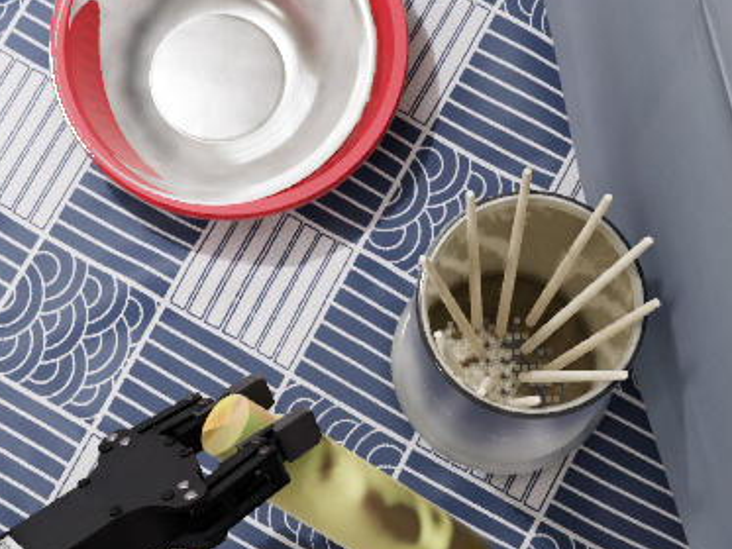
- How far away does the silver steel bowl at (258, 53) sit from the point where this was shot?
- 117.8 centimeters from the camera.
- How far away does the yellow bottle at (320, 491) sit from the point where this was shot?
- 98.5 centimeters from the camera.
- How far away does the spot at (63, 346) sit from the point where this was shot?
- 114.6 centimeters from the camera.
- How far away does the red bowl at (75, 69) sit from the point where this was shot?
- 113.0 centimeters from the camera.
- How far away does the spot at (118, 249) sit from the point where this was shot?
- 115.8 centimeters from the camera.
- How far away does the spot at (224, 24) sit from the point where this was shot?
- 118.1 centimeters from the camera.
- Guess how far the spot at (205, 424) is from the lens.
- It's roughly 98.3 centimeters from the lens.
